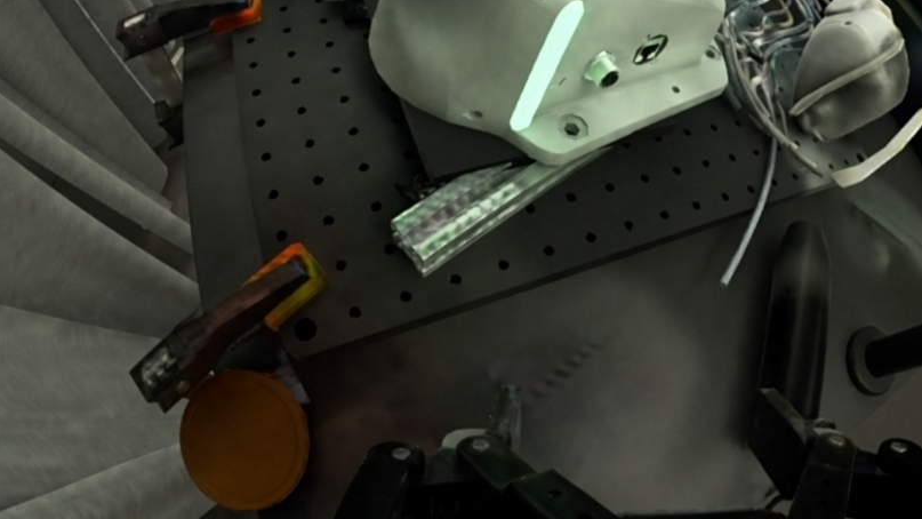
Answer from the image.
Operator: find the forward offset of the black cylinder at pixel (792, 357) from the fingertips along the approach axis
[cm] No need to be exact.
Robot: In the pointing direction, the distance still to close between the jaws and the black cylinder at pixel (792, 357) is 8 cm.
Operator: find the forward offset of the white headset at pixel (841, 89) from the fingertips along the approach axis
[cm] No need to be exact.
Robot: In the pointing direction, the distance still to close between the jaws and the white headset at pixel (841, 89) is 18 cm.
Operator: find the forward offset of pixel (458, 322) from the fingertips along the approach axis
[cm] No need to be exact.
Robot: In the pointing direction, the distance still to close between the jaws and pixel (458, 322) is 8 cm.
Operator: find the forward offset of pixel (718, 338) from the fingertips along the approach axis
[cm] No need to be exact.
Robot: In the pointing direction, the distance still to close between the jaws and pixel (718, 338) is 11 cm.
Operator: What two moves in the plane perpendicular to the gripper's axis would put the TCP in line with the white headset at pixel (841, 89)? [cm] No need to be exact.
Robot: In the gripper's own frame, pointing the fingers straight at the white headset at pixel (841, 89) calls for a shift of 19 cm right and 16 cm up.
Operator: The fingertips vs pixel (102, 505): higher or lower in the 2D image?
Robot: In the 2D image, the fingertips appear higher than pixel (102, 505).
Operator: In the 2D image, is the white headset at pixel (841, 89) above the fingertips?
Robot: Yes.
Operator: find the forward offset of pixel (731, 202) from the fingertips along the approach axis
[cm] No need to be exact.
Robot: In the pointing direction, the distance still to close between the jaws and pixel (731, 202) is 15 cm.
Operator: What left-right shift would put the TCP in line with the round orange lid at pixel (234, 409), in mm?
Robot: The off-center distance of the round orange lid at pixel (234, 409) from the gripper centerline is 177 mm left.
